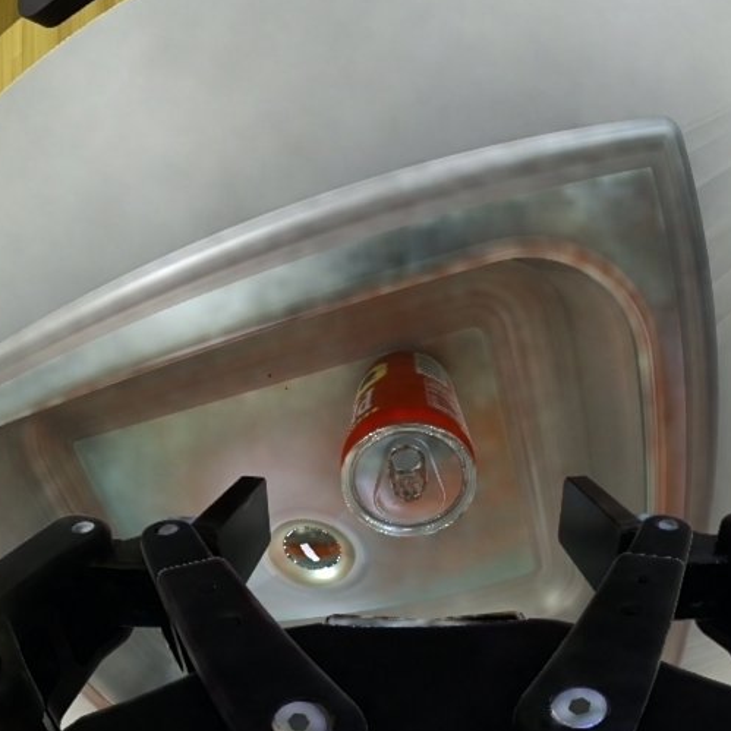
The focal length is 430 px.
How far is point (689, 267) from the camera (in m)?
0.132
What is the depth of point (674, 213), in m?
0.128
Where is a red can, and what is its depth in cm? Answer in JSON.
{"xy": [402, 479], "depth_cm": 16.3}
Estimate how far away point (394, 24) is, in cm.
11.6
